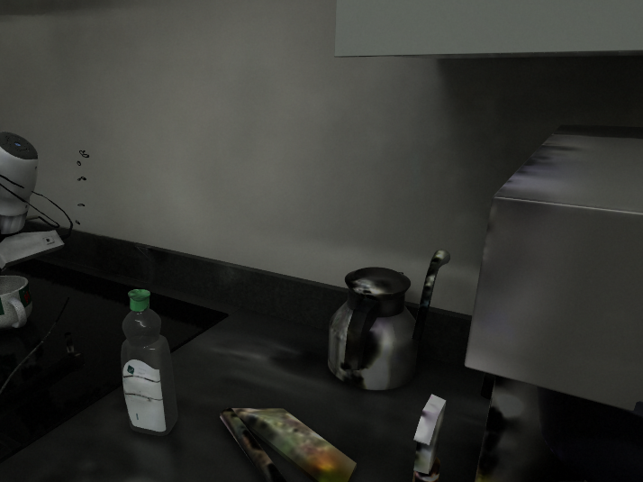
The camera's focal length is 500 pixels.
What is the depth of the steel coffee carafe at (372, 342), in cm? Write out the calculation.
True span ≈ 21.7 cm
Opposite edges: (371, 390), (376, 266)
Span in the image = √((376 - 371)² + (390 - 266)²) = 124 px
Depth = focal length × true span / span in the image = 500 × 21.7 / 124 = 87.5 cm
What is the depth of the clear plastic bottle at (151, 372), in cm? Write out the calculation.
True span ≈ 7.3 cm
Opposite edges: (122, 376), (172, 370)
Span in the image = √((172 - 122)² + (376 - 370)²) = 50 px
Depth = focal length × true span / span in the image = 500 × 7.3 / 50 = 73.0 cm
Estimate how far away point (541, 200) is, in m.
0.25
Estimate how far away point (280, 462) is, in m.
0.72
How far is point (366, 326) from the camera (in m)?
0.82
